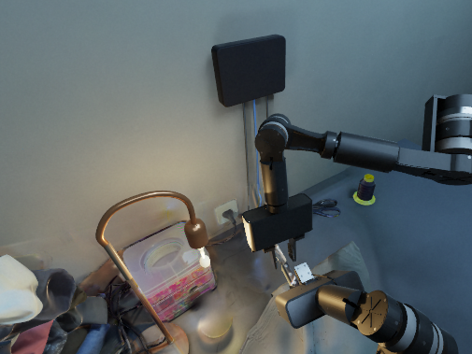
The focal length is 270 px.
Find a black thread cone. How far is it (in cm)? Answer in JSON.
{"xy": [363, 188], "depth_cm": 93.8}
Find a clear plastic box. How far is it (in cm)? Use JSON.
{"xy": [174, 298], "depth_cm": 65.4}
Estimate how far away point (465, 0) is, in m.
1.018
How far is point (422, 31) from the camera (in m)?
0.960
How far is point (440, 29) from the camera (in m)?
1.019
